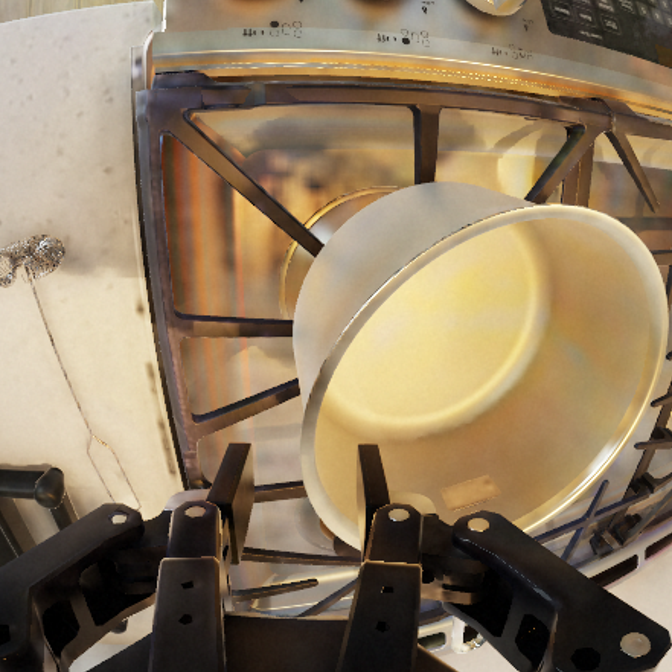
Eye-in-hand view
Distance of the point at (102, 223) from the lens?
9.7 inches
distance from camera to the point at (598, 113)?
9.3 inches
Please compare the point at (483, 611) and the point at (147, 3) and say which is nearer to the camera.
the point at (483, 611)
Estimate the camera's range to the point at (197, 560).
3.3 inches
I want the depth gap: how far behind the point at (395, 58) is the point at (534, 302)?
2.5 inches
